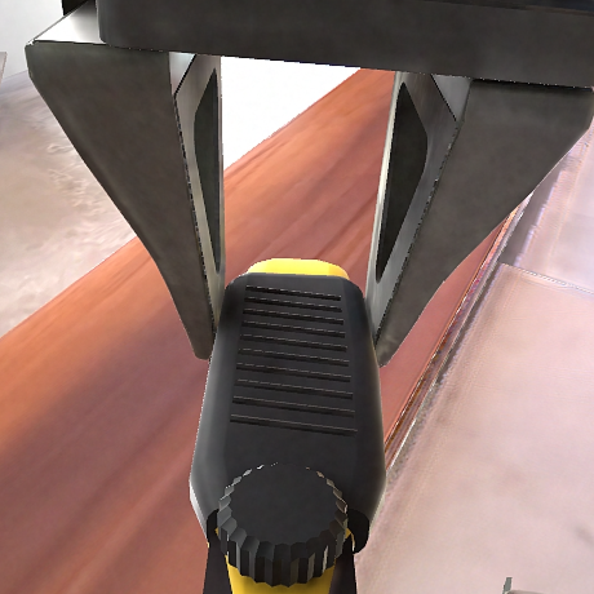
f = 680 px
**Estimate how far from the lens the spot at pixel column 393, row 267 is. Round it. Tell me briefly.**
Close to 13 cm.

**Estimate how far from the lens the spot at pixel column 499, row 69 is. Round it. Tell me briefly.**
Looks like 9 cm.

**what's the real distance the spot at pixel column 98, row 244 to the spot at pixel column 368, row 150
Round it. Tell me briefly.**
Estimated: 163 cm.

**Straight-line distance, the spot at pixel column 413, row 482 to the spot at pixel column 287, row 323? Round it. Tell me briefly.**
About 15 cm, straight-line.

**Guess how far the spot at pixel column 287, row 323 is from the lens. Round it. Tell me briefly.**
Approximately 14 cm.

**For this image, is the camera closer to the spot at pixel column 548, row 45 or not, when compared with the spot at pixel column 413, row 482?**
Yes.

